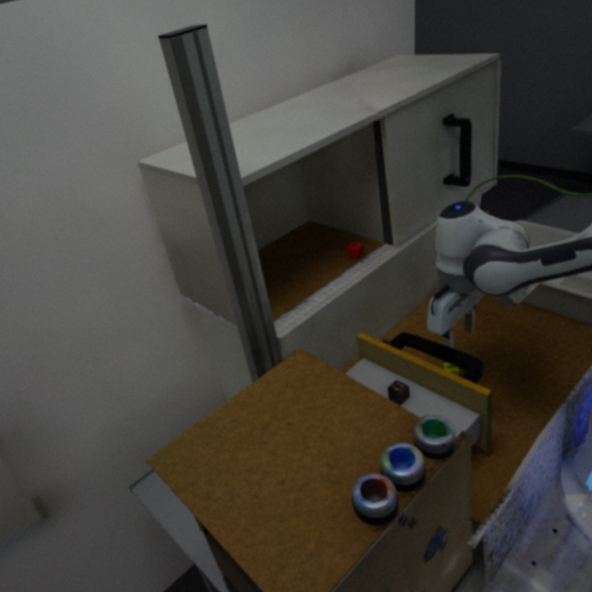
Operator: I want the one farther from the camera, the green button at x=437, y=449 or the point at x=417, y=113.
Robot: The point at x=417, y=113
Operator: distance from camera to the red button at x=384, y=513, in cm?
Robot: Approximately 82.5 cm
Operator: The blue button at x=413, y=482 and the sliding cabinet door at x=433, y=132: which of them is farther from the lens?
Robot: The sliding cabinet door
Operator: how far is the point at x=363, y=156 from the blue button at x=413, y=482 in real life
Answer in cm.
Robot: Approximately 85.4 cm
